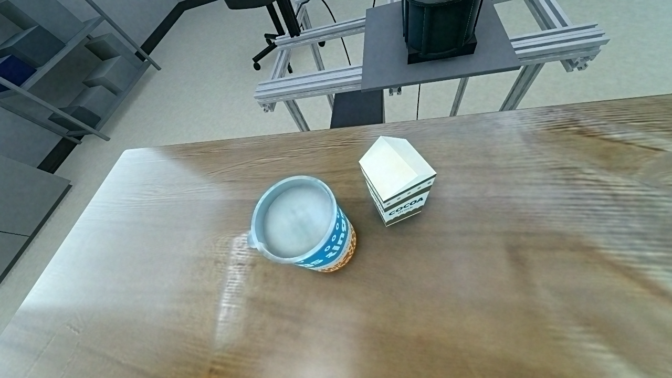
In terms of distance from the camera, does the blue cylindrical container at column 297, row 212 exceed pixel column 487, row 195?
no

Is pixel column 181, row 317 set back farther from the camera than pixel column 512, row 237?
yes

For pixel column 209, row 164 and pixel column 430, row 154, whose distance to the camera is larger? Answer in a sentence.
Between pixel column 430, row 154 and pixel column 209, row 164, the one that lies farther from the camera is pixel column 209, row 164.

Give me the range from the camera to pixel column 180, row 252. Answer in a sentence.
Pixel column 180, row 252 has a depth from the camera of 26.1 cm.

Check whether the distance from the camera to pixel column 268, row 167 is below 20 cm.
no

